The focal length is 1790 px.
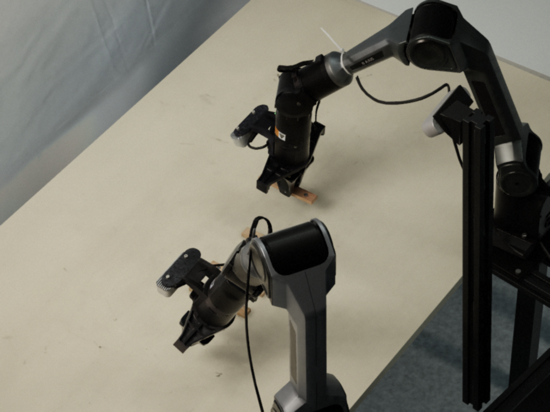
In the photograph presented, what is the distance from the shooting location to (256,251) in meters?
2.267

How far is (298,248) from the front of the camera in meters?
2.268

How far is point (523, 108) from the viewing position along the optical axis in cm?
314.4

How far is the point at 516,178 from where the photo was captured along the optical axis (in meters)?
2.763

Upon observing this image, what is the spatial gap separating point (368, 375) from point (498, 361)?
3.410 feet

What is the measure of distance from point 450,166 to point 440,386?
76.2 centimetres

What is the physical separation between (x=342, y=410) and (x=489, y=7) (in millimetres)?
1137

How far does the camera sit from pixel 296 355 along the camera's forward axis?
235.2 cm

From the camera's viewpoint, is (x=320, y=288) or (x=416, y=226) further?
(x=416, y=226)

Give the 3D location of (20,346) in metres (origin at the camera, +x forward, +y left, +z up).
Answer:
(2.787, 0.396, -0.218)

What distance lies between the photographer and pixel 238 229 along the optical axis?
9.689 feet

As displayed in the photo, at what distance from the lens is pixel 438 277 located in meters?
2.864

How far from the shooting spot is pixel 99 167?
3070 millimetres

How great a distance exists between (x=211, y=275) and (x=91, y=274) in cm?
33.0

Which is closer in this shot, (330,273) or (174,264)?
(330,273)

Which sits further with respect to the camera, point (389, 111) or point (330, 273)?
point (389, 111)

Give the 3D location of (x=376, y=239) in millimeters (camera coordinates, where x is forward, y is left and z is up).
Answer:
(2927, -165, -55)

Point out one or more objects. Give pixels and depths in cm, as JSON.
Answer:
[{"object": "wooden stick", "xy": [302, 195], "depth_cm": 294.0}]
